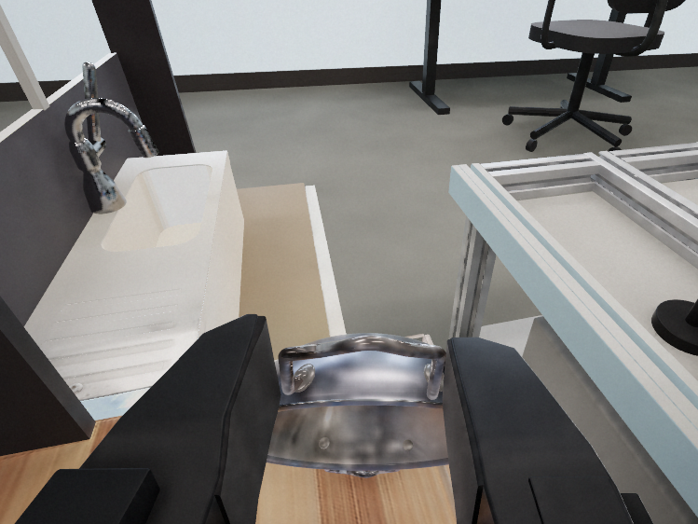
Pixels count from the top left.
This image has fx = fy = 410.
In the real scene, the white cupboard near (329,282) and the spot at pixel (386,275) are separated by 71.9 cm, point to point.
In the real scene, the spot at pixel (326,271) and the spot at pixel (399,149) are separated by 154.0 cm, point to point.
In the real scene, the spot at pixel (363,368) and the spot at pixel (114,199) are separated by 38.8 cm, point to point.
